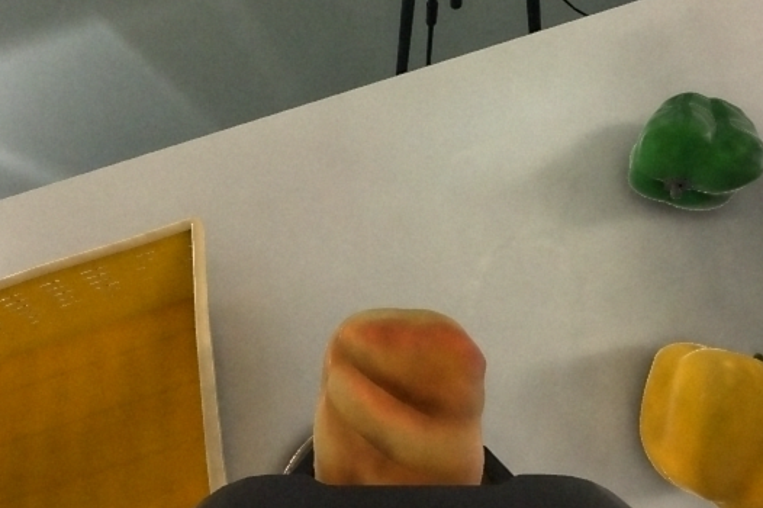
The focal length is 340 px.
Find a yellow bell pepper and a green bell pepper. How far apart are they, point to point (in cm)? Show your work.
Yellow bell pepper: pixel (752, 424), depth ≈ 17.8 cm
Green bell pepper: pixel (689, 153), depth ≈ 23.3 cm
Offset across the image ≈ 15.7 cm
Depth offset = 23.3 − 17.8 = 5.5 cm
Total distance = √(offset across the image² + depth offset²) = √(15.7² + 5.5²) = 16.6 cm
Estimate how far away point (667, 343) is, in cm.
25.2
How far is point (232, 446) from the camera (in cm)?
27.5
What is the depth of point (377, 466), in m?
0.10
